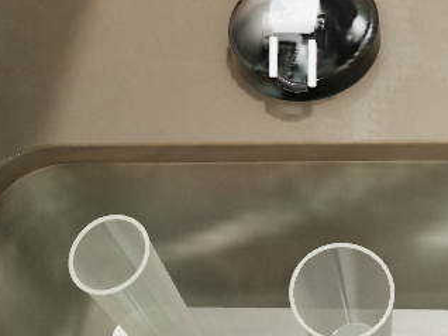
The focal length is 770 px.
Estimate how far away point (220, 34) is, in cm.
50.6
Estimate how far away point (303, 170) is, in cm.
47.1
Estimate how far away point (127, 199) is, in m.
0.51
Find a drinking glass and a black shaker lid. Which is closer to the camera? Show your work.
Drinking glass: pixel (327, 301), depth ≈ 56.6 cm
Black shaker lid: pixel (337, 26), depth ≈ 45.4 cm
Depths: 45.4 < 56.6
Closer: black shaker lid
